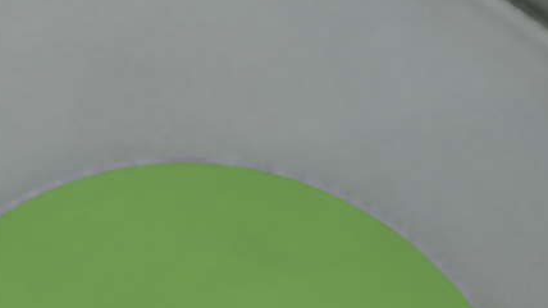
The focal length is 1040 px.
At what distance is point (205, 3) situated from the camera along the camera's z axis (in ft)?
0.695

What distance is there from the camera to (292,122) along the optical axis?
0.202 m

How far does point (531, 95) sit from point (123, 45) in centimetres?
8.1

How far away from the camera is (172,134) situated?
199 millimetres

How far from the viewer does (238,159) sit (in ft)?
0.649

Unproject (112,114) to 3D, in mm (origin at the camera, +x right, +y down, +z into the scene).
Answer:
(-31, -8, 200)

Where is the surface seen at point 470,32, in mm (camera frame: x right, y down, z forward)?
(39, -25, 214)

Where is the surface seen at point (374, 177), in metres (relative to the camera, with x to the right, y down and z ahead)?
(0.019, 0.004, 0.199)

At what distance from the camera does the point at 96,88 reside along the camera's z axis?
0.661 ft

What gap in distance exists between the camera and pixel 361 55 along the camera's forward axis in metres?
0.210

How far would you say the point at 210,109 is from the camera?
20.2 cm

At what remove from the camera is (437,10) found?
0.706 feet

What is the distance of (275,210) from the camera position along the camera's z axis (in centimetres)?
10.6

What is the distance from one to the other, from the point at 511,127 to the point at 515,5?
0.032 metres
